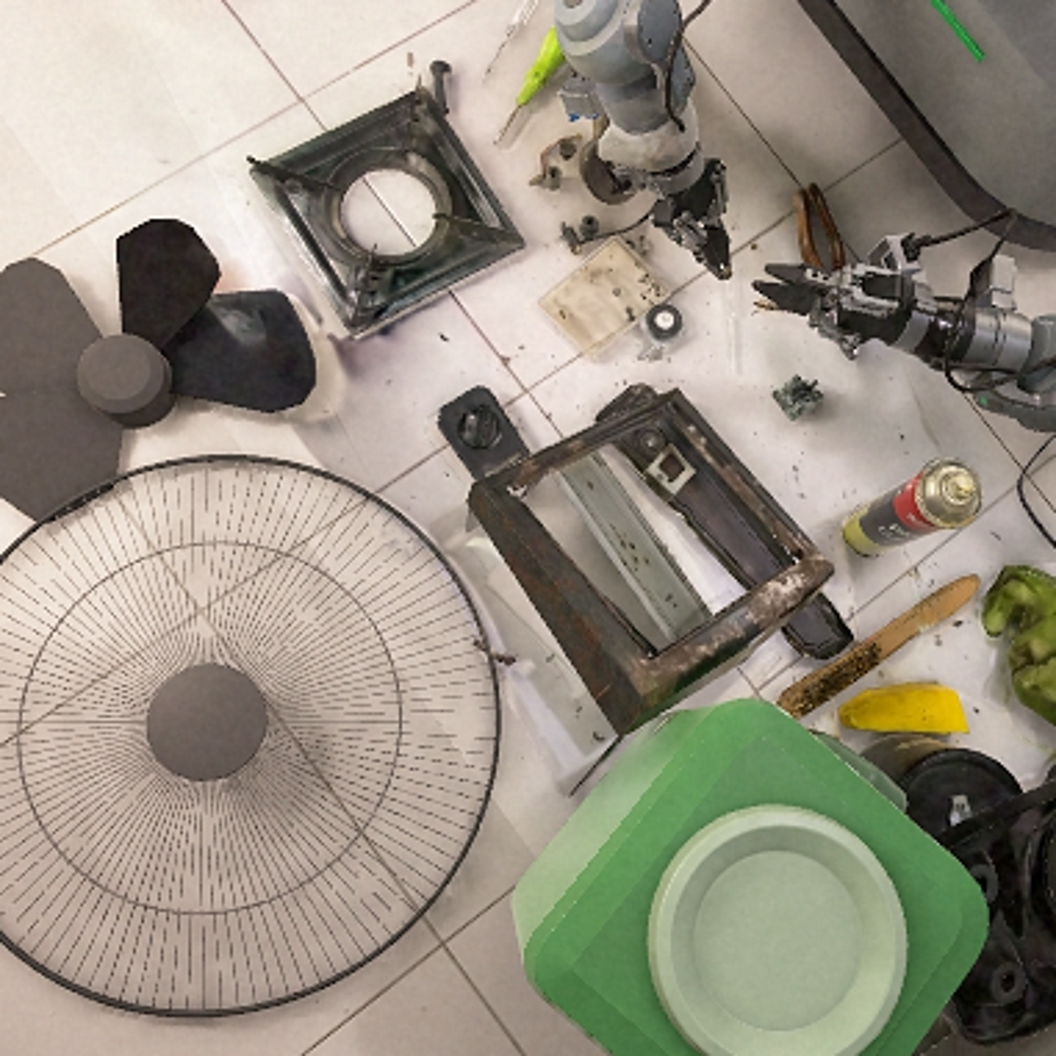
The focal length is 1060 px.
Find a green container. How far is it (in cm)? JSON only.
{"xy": [672, 885], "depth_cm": 71.4}
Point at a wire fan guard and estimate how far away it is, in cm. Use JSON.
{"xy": [184, 722], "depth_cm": 97.5}
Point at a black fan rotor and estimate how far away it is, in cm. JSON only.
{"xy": [145, 370], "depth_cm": 104.6}
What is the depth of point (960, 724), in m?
1.104
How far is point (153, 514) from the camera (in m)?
1.050
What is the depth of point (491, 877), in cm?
106.0
